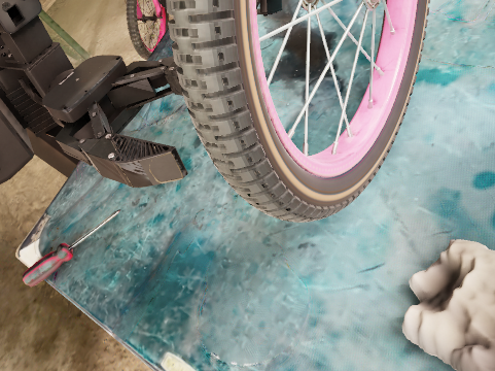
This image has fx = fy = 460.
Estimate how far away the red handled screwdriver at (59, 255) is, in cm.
65.6
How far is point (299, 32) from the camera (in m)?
0.680
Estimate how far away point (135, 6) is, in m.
1.999
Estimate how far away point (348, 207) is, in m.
0.475
